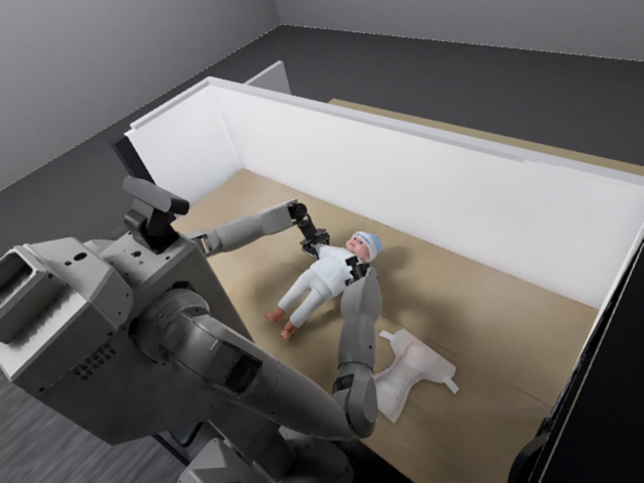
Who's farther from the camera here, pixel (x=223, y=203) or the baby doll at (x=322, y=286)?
Pixel (x=223, y=203)
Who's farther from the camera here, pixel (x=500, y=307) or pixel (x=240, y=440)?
Pixel (x=500, y=307)
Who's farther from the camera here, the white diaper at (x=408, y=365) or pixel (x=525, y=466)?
The white diaper at (x=408, y=365)
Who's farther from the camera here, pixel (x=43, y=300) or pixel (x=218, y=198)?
Pixel (x=218, y=198)
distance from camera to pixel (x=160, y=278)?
0.82 m
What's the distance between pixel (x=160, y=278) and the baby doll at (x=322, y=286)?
0.76 m
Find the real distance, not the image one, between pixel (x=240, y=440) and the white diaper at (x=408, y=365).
0.58 m
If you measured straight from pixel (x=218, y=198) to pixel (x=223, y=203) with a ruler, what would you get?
0.06 m
